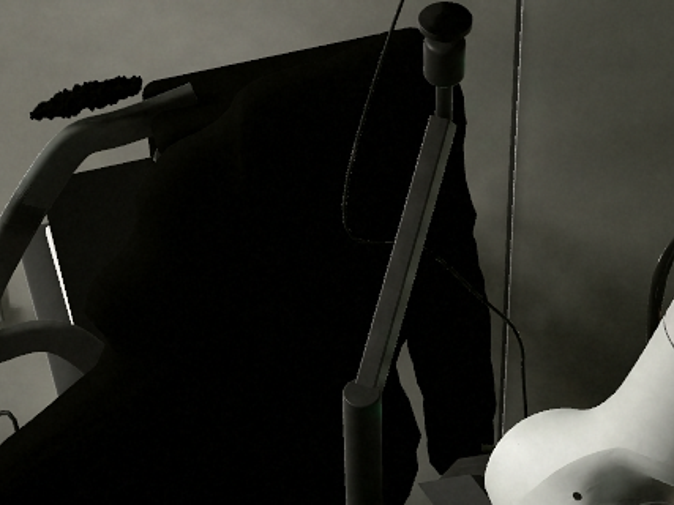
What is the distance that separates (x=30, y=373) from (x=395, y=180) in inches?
41.22

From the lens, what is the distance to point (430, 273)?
2.33 metres

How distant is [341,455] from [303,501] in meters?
0.09

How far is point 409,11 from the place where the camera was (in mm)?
2568

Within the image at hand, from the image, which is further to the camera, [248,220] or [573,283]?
[573,283]

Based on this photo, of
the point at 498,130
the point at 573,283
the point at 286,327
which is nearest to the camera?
the point at 286,327

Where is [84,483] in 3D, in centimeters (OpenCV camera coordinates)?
(-28.4, 26.0, 241.9)

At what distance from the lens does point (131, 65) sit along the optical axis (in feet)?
8.76

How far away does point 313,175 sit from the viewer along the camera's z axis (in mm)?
2183

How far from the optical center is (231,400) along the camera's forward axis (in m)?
2.38

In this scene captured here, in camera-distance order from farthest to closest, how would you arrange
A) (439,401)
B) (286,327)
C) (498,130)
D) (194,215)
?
(498,130) > (439,401) > (286,327) > (194,215)

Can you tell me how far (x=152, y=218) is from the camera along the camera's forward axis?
2.18 metres

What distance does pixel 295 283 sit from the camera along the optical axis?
227.8 cm

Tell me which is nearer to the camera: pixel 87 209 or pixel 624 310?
pixel 87 209

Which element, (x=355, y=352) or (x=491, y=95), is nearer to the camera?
(x=355, y=352)

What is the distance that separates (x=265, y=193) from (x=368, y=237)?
0.15m

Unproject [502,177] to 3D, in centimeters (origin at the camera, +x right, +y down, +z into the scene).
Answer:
(21.1, -9.6, 274.5)

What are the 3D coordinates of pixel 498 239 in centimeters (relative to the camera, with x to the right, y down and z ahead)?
(21.1, -1.8, 282.4)

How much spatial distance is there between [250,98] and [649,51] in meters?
0.65

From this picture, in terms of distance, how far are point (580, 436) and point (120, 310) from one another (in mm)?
869

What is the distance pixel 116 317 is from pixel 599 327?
88.9 cm

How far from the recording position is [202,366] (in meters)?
2.32

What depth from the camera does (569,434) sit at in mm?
1498
